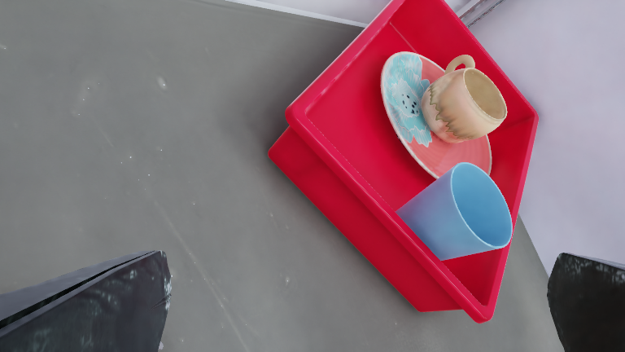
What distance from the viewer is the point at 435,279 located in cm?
51.6

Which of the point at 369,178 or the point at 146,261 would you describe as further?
the point at 369,178

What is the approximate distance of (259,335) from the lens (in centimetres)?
45.5

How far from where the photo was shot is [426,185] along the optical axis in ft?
2.29

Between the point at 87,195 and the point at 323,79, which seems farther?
the point at 323,79

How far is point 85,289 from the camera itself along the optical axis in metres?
0.07

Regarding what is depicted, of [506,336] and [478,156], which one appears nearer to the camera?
[506,336]

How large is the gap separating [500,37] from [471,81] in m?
0.19

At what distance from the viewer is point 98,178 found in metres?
0.43

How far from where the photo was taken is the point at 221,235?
1.564ft

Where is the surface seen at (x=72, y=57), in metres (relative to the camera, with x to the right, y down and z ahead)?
(-0.212, -0.104, 0.463)

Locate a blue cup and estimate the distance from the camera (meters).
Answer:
(481, 222), 0.548 meters

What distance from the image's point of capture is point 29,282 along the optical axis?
36.5 cm

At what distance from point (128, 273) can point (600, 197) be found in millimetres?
832

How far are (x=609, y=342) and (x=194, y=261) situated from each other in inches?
15.46

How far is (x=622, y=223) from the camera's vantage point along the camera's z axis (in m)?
0.76

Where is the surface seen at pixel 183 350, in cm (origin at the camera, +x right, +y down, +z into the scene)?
(-10.1, 13.6, 40.9)

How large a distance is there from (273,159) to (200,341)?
0.20m
